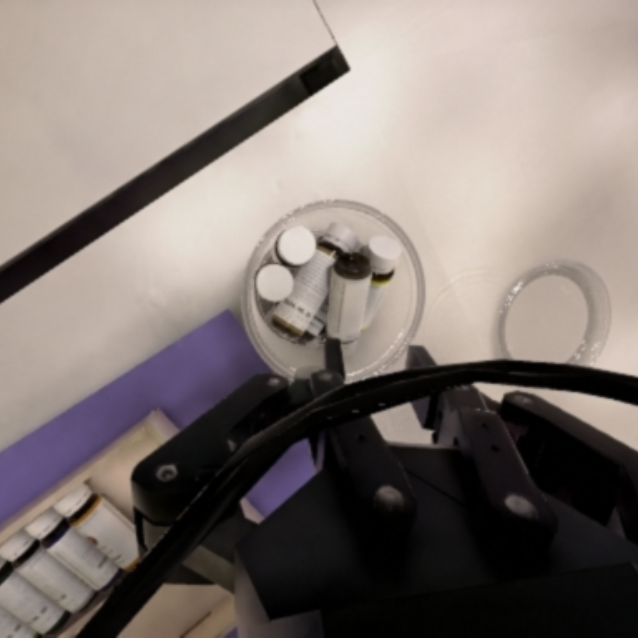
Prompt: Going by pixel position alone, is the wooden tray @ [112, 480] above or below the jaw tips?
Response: below

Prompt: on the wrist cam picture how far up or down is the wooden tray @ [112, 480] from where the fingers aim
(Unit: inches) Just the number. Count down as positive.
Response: 5.3

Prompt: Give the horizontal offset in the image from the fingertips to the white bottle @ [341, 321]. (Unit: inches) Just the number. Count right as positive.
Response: -0.4

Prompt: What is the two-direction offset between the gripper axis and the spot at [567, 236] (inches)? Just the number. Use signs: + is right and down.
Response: 8.1, -1.5

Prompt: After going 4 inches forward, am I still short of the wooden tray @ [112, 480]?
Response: no

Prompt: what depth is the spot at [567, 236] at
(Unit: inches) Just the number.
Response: 13.0

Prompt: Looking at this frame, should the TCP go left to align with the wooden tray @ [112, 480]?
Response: yes

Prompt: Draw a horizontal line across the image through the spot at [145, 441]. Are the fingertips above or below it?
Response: above

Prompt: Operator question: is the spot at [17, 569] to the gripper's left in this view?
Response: yes

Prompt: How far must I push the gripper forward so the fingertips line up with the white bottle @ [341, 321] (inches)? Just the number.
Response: 2.5

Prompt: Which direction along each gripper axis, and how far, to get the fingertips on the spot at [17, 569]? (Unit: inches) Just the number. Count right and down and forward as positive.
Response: -9.2, 6.8, 0.5

